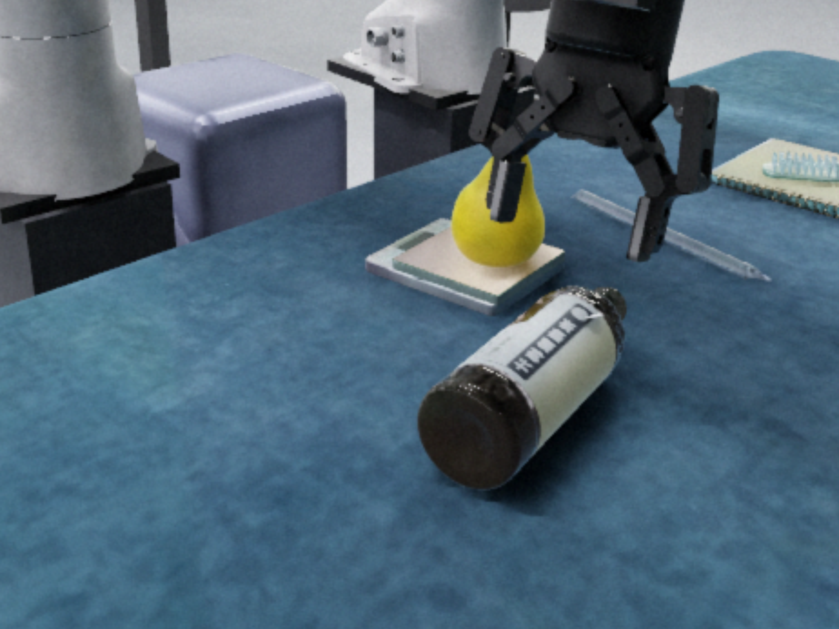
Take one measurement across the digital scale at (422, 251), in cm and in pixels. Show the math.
Actual size ≈ 12.9 cm
Edges: (387, 247), (539, 285)
Size in pixels = √((539 - 387)² + (285 - 247)²) = 157 px
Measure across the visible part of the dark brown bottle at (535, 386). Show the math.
Actual size ≈ 6.2 cm
Edges: (490, 341), (566, 417)
Size in pixels = √((566 - 490)² + (417 - 341)²) = 107 px
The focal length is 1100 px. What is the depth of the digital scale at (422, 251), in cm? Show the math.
Depth = focal length × actual size / size in pixels = 1100 × 12.9 / 157 = 90.4 cm
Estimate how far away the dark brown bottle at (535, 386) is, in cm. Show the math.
Depth = focal length × actual size / size in pixels = 1100 × 6.2 / 107 = 63.7 cm
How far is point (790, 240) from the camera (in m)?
0.948
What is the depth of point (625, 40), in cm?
60.2
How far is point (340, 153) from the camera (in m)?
1.252
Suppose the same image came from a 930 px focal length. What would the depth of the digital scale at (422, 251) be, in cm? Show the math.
Depth = focal length × actual size / size in pixels = 930 × 12.9 / 157 = 76.4 cm
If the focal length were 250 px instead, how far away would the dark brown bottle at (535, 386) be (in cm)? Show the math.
Depth = focal length × actual size / size in pixels = 250 × 6.2 / 107 = 14.5 cm
